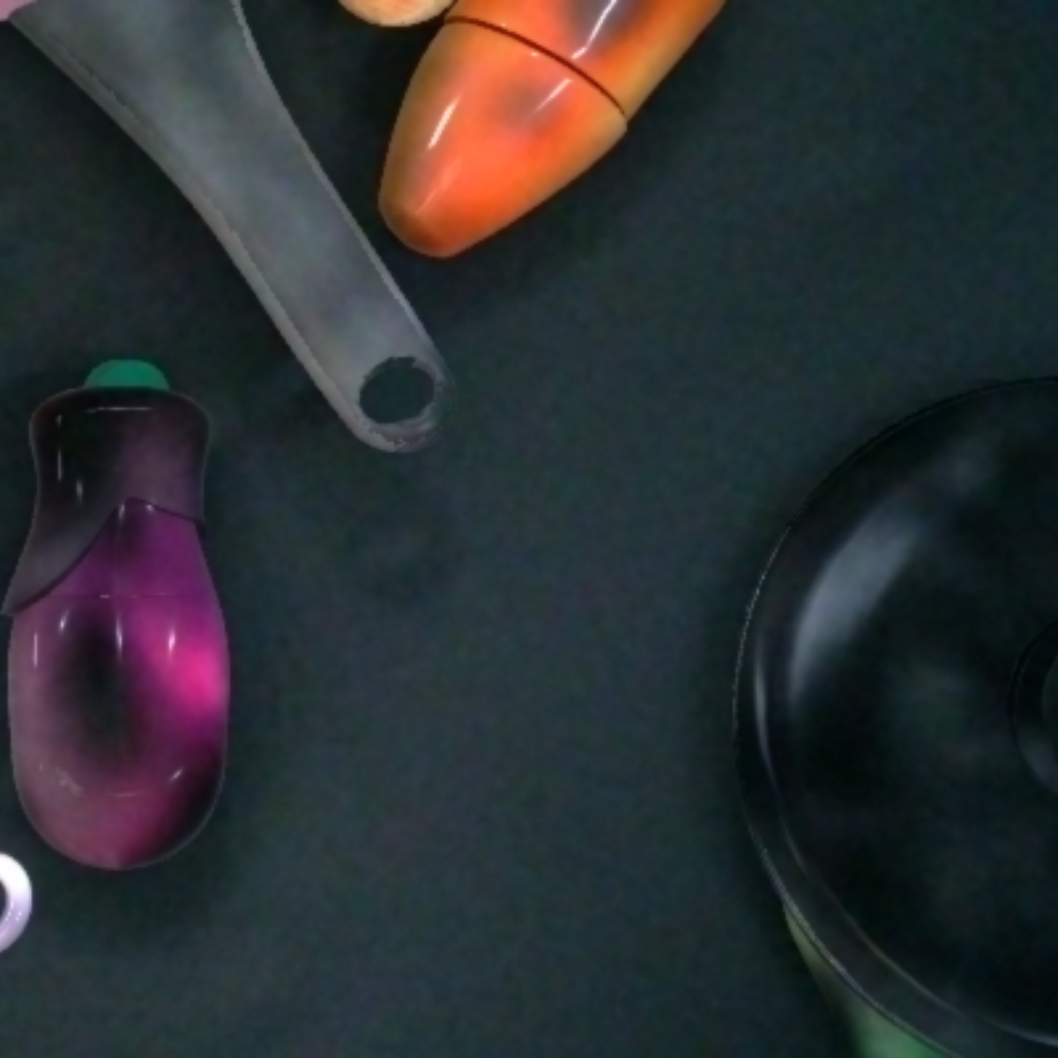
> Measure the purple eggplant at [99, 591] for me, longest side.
0.076 m
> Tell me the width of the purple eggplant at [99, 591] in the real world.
0.031 m
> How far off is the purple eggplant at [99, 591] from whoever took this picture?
0.547 m
